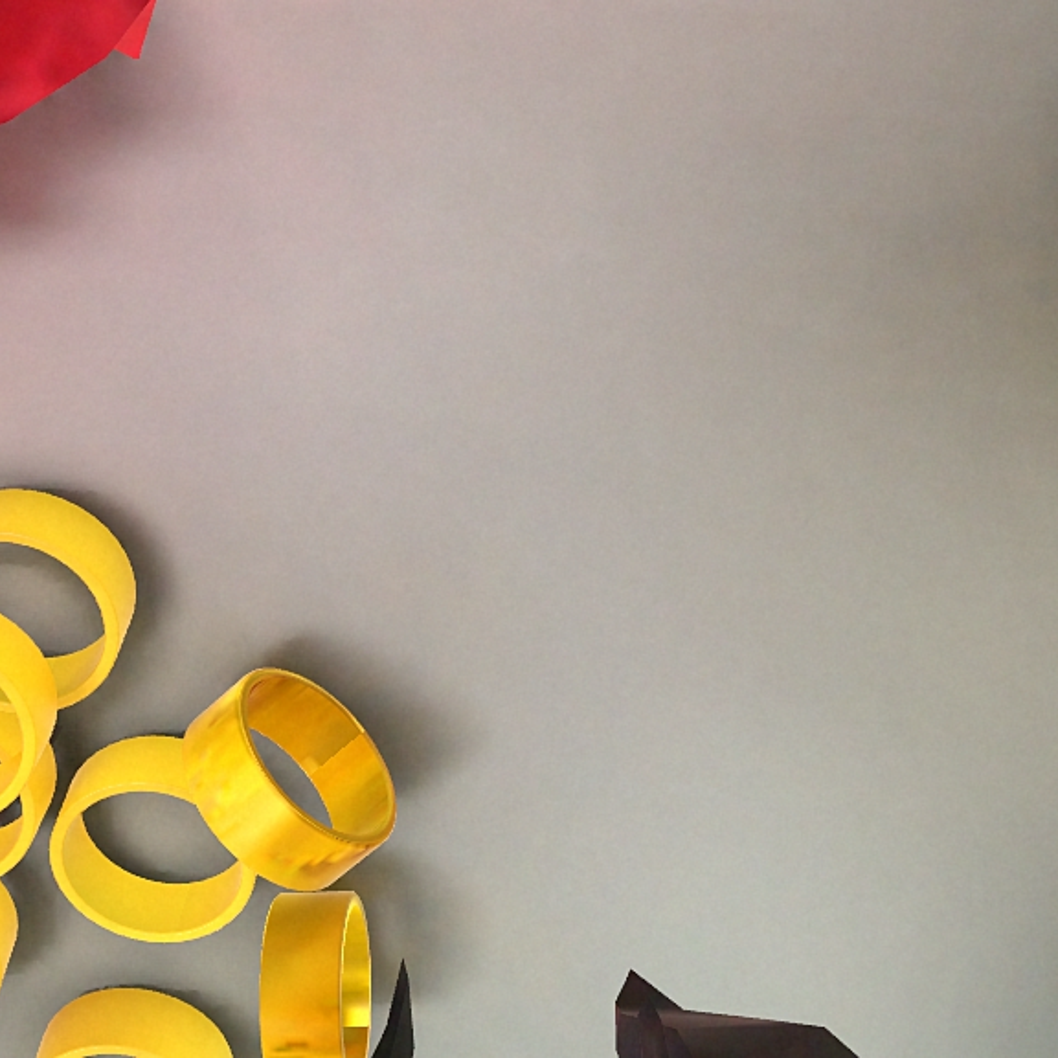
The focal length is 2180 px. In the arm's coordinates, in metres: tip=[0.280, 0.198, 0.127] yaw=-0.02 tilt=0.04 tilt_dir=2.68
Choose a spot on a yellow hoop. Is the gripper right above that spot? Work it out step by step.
Yellow hoop: at (234, 763)
Where the gripper would land: (562, 213)
Error right in the picture ≈ -0.035 m
Error up in the picture ≈ -0.057 m
Picture right, in the arm's axes = (cos(yaw), sin(yaw)) = (cos(-0.02), sin(-0.02)) = (1.000, -0.020)
Picture up, in the arm's axes = (-sin(yaw), cos(yaw)) = (0.020, 1.000)
Move = error right × picture right + error up × picture up = -0.035 × (1.000, -0.020) + (-0.057) × (0.020, 1.000) = (-0.036, -0.056) m
Target = tip + move = (0.280, 0.198) + (-0.036, -0.056) = (0.244, 0.142) m
Distance to move = √((-0.036)² + (-0.056)²) = 0.067 m
Lined up (within 0.02 m)? 0.067 ≥ 0.02, so no
